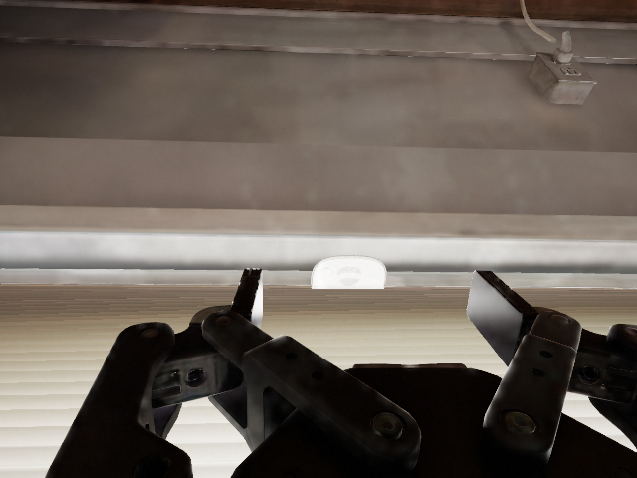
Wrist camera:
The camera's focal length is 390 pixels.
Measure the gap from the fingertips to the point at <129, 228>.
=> approximately 7.5 inches
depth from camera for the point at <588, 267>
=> approximately 12.3 inches
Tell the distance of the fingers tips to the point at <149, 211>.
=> approximately 7.5 inches
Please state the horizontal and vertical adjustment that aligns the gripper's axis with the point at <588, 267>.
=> right by 8.1 inches, down by 2.0 inches
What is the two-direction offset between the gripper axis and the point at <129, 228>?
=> left by 5.9 inches, down by 0.4 inches
